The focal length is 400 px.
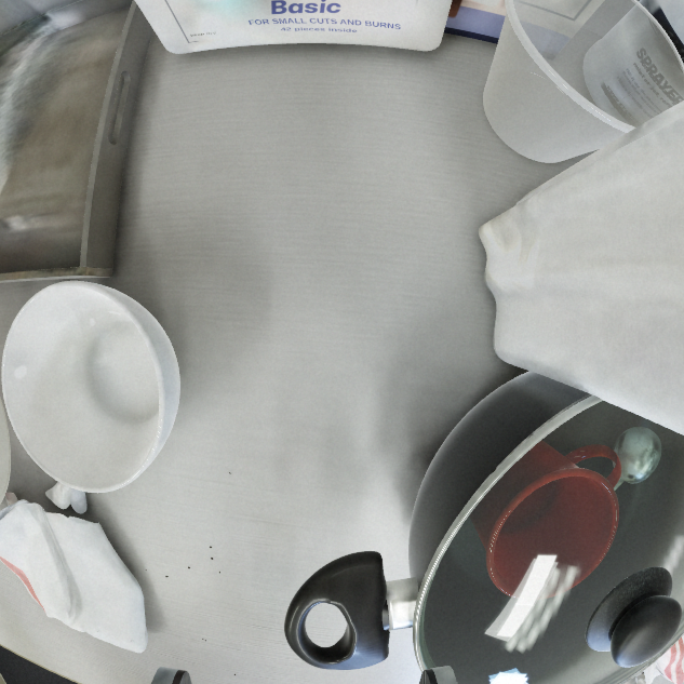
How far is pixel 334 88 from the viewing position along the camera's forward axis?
0.832 ft

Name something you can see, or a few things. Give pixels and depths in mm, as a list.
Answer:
- white towel (62,558): 272 mm
- translucent plastic container (563,22): 184 mm
- grey tray (2,192): 258 mm
- white bowl (88,373): 266 mm

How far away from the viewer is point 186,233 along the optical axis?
10.42 inches

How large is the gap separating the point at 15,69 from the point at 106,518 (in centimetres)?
45.6

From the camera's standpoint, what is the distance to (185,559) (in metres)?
0.287

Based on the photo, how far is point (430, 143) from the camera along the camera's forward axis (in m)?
0.256

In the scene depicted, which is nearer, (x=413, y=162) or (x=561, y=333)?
(x=561, y=333)

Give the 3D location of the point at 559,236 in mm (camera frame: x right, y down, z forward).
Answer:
(95, -49, 157)

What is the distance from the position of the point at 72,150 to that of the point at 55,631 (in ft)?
1.719

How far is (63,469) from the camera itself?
0.211m

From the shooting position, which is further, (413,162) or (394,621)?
(413,162)

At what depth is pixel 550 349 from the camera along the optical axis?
0.595ft

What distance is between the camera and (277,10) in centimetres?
20.5

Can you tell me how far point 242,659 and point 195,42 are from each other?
0.539 meters

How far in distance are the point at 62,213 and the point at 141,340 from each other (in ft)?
0.433

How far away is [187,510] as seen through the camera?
283mm

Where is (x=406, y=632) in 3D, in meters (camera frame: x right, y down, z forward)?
(0.064, 0.253, 0.289)
